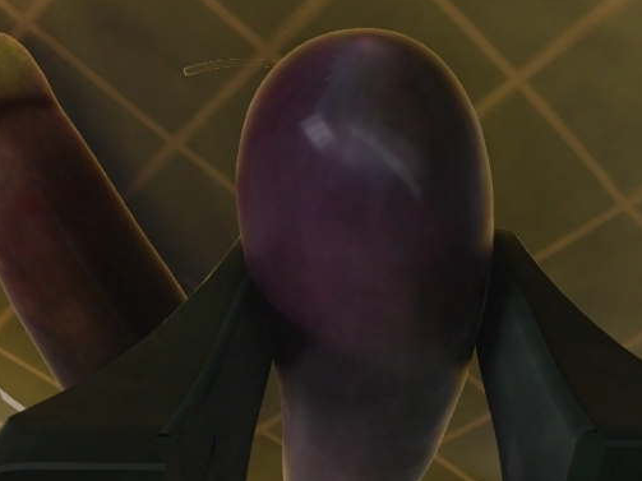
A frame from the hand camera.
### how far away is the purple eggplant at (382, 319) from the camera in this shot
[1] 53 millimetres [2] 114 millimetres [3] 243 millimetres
[2]

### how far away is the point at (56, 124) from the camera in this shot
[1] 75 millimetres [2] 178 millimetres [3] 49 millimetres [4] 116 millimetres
[2]

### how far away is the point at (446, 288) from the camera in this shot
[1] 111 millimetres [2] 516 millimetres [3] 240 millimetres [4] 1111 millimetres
[1]

